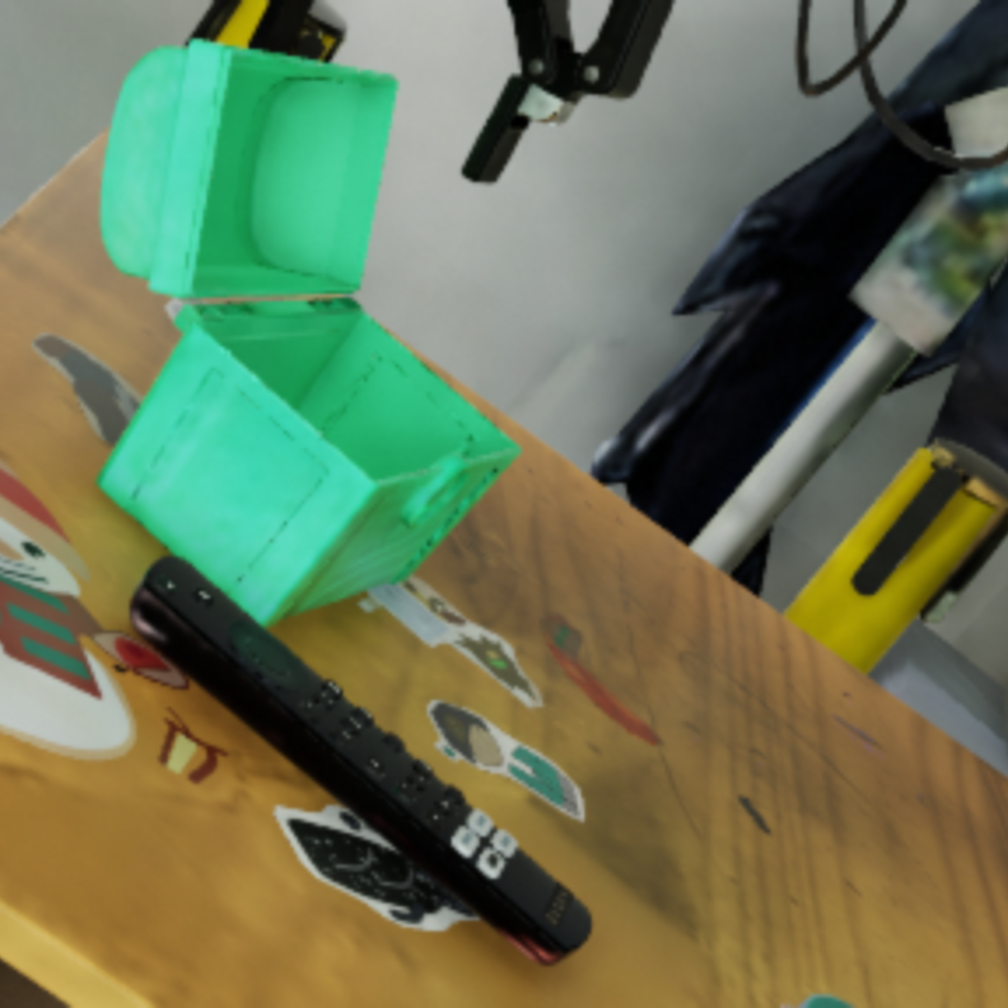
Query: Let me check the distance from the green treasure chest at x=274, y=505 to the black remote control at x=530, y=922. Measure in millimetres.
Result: ~147 mm
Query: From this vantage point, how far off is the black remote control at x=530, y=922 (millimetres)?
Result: ~675 mm
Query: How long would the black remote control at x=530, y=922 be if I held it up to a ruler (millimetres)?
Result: ~154 mm
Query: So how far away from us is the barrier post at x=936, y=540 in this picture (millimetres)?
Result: ~1473 mm
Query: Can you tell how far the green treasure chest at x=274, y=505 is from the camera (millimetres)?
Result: ~744 mm
